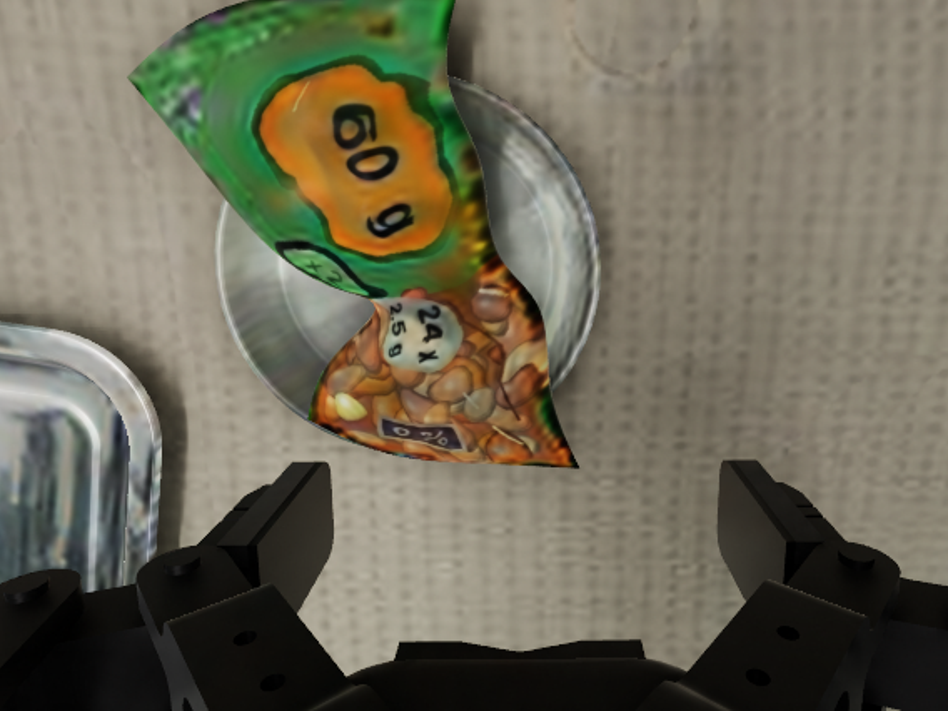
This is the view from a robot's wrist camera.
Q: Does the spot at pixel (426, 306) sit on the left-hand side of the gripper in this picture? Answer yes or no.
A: Yes
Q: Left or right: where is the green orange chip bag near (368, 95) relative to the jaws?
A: Left
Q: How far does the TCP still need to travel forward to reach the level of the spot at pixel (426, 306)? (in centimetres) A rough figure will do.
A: Approximately 8cm
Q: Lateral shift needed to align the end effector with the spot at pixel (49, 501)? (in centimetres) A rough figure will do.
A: Left 20cm
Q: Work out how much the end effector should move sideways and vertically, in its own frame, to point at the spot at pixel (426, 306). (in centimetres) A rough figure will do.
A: Left 4cm / up 3cm
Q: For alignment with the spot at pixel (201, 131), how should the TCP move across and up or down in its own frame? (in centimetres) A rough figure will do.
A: Left 10cm / up 9cm
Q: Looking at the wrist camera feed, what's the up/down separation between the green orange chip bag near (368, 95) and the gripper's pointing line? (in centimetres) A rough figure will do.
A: Up 10cm
